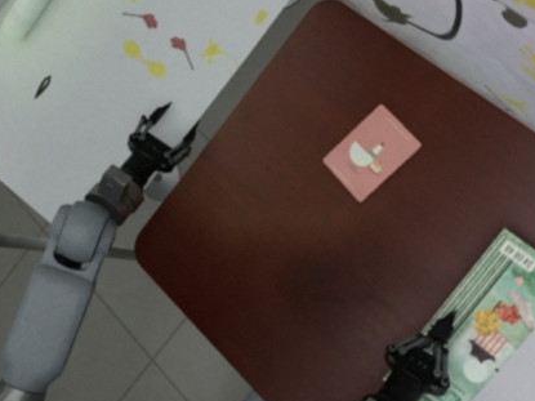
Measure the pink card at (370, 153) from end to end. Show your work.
True size ≈ 13.3 cm
Endpoints: (341, 181), (402, 124)
Size in the image = √((402 − 341)² + (181 − 124)²) = 83 px
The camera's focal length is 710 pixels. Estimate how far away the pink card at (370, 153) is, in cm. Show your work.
Depth = focal length × true size ÷ size in the image = 710 × 13.3 ÷ 83 = 113.8 cm
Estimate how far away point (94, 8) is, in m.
1.302
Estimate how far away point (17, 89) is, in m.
1.344
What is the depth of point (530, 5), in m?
0.551
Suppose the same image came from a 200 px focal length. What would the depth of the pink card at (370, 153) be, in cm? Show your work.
Depth = focal length × true size ÷ size in the image = 200 × 13.3 ÷ 83 = 32.0 cm
